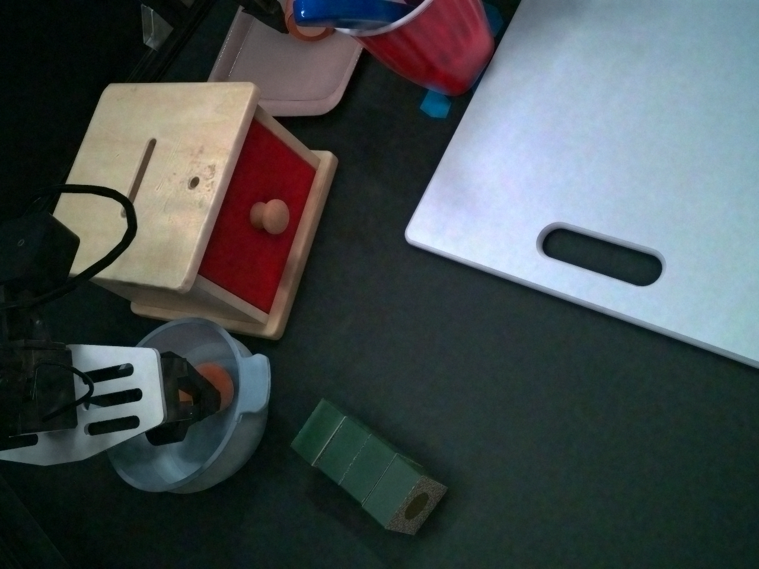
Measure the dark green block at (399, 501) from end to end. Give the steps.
Actual span ≈ 4.4 cm
Edge pixels: (382, 526), (424, 468)
Span in the image = √((424 - 382)² + (526 - 468)²) = 72 px
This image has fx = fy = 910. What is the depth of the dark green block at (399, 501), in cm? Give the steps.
Distance = focal length · actual span / span in the image = 910 · 4.4 / 72 = 55.6 cm
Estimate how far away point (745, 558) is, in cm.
45.9
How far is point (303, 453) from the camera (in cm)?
56.3
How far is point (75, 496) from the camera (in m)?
0.697
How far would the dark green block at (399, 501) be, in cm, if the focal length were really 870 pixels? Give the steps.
Distance = focal length · actual span / span in the image = 870 · 4.4 / 72 = 53.2 cm
